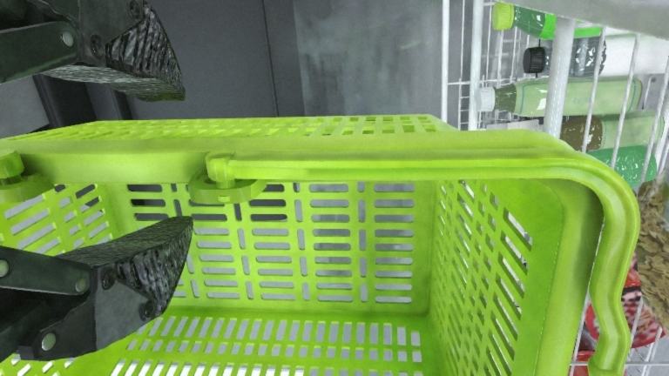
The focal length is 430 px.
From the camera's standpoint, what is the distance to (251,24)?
65.3 centimetres

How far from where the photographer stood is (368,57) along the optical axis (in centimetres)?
93.5

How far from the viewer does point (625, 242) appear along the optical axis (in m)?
0.14

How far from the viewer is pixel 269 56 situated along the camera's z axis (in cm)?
67.3

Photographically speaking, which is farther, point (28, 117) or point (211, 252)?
point (28, 117)

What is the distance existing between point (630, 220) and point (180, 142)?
0.16m

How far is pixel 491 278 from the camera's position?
8.84 inches

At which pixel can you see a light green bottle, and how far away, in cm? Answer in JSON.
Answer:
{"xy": [531, 93], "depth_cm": 53.2}

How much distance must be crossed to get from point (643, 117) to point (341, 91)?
586 mm

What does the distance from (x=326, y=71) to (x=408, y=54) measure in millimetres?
184

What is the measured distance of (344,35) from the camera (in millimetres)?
919

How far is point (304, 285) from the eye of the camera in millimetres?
1234

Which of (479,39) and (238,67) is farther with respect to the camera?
(238,67)

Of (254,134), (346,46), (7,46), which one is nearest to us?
(7,46)

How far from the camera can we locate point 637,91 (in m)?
0.52

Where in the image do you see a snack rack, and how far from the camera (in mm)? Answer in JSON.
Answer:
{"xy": [639, 15], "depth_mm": 197}

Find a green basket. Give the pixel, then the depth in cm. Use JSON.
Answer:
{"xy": [549, 190], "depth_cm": 15.1}

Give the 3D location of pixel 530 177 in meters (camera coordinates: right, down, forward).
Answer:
(0.061, -0.003, 0.133)

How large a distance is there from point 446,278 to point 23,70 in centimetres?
29.0

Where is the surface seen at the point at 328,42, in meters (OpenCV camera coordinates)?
(-0.012, -0.315, 0.929)
